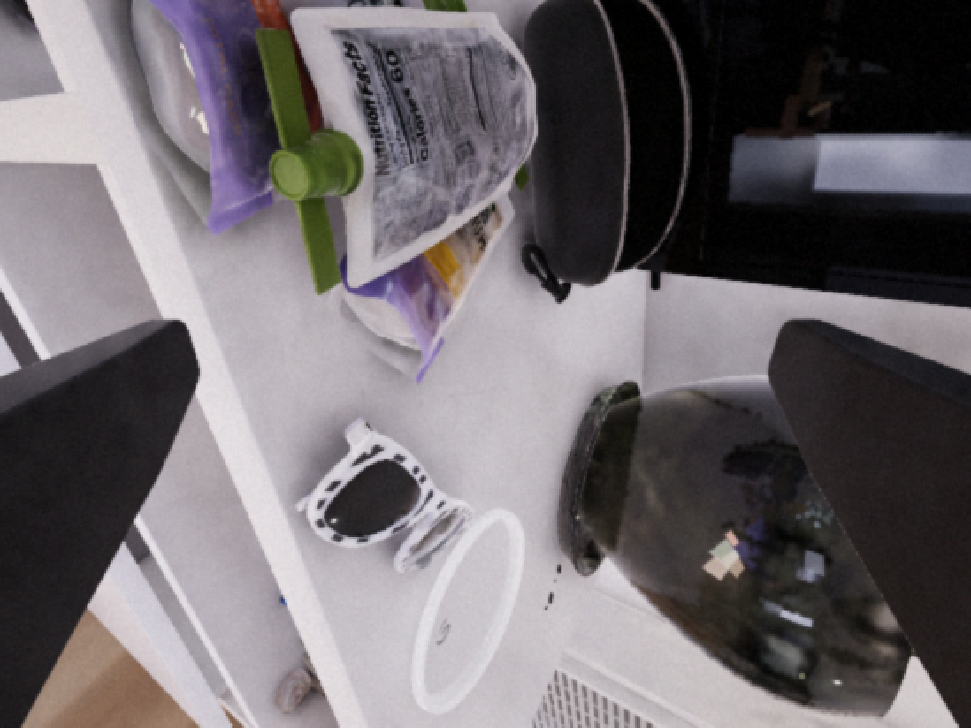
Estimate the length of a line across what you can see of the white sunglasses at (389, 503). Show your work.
Actual size ≈ 4.1 cm
Edges: (361, 545), (418, 461)
Size in the image = √((418 - 361)² + (545 - 461)²) = 102 px
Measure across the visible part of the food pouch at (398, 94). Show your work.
Actual size ≈ 7.8 cm
Edges: (389, 7), (415, 255)
Size in the image = √((415 - 389)² + (255 - 7)²) = 249 px
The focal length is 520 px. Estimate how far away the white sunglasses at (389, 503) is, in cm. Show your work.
Depth = focal length · actual size / size in the image = 520 · 4.1 / 102 = 20.9 cm
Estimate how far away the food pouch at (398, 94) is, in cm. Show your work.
Depth = focal length · actual size / size in the image = 520 · 7.8 / 249 = 16.3 cm
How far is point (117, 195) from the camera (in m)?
0.158
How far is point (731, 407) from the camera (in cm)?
39.7
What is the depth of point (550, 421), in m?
0.397
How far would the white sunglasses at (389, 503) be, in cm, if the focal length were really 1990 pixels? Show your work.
Depth = focal length · actual size / size in the image = 1990 · 4.1 / 102 = 80.0 cm
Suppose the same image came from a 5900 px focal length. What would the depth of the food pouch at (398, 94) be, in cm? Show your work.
Depth = focal length · actual size / size in the image = 5900 · 7.8 / 249 = 184.8 cm
